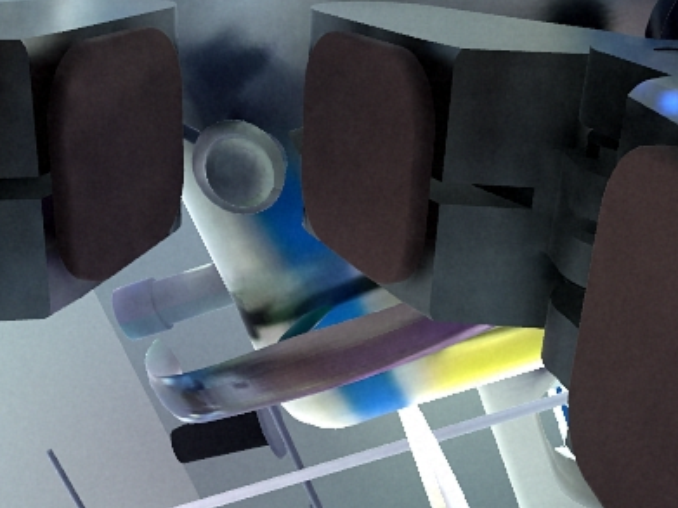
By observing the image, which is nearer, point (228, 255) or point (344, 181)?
point (344, 181)

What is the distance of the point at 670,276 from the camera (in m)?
0.07

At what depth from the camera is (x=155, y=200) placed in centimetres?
12.7

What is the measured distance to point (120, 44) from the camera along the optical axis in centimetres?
11.2

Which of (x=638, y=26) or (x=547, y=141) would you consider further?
(x=638, y=26)

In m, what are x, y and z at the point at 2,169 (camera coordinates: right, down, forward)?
(-0.038, -0.010, 0.102)

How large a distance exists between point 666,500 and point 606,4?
10.9cm

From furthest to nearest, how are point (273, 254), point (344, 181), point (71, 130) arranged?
point (273, 254), point (344, 181), point (71, 130)

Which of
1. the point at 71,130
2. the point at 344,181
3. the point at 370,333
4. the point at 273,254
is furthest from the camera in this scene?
the point at 273,254

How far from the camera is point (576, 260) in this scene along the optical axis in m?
0.10

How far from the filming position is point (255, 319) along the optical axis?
0.18 meters

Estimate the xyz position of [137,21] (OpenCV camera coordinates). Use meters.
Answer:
(-0.026, -0.030, 0.121)

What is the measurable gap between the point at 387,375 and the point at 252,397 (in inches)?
1.55

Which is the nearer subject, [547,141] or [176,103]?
[547,141]

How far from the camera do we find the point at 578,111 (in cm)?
10.5

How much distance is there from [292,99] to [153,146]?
4.1cm

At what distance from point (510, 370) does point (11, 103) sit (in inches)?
4.62

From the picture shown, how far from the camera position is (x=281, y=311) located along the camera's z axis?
18.0 cm

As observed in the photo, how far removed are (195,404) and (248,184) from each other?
4.0 cm

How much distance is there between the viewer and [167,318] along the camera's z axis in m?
0.23

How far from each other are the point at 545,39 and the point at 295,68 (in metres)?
0.06

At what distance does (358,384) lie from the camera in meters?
0.18

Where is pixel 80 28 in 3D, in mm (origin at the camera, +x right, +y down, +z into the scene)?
(-30, -26, 108)
